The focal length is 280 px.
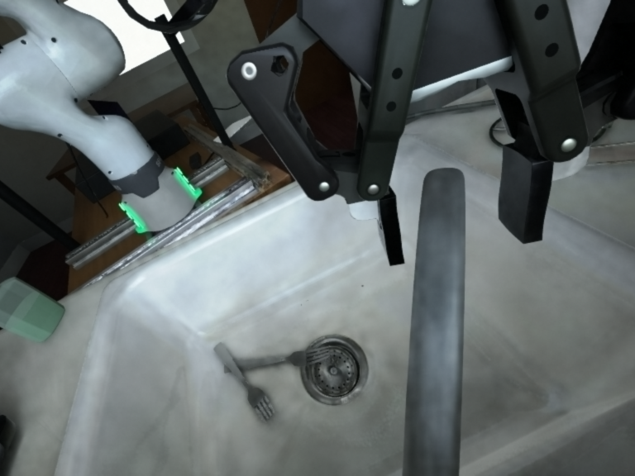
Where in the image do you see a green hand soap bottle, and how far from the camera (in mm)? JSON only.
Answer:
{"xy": [20, 304], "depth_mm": 395}

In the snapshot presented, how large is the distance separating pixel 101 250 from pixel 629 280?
96.6 centimetres

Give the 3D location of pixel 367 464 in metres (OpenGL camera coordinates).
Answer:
(0.061, -0.299, -0.385)

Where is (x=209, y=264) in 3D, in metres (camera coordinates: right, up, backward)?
(-0.200, -0.048, -0.490)

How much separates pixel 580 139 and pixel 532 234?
0.129ft

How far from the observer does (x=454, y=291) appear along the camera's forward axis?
170mm

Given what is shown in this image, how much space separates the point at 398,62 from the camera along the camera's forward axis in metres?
0.085

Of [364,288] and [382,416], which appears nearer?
[382,416]

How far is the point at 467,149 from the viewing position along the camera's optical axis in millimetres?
475

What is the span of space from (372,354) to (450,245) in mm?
357

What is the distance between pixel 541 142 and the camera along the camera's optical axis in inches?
4.12

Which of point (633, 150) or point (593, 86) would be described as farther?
point (633, 150)

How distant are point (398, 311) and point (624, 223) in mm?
289

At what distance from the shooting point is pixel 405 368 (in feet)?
1.486

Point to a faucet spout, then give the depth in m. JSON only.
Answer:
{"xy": [433, 282], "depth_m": 0.174}

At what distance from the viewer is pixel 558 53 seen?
86 millimetres

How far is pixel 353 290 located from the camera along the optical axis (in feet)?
1.861

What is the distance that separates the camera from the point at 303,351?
1.676 feet

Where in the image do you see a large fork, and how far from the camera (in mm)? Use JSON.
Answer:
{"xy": [299, 361], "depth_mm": 501}

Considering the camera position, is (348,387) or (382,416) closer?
(382,416)

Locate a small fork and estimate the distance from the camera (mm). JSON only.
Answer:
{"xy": [255, 401], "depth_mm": 463}
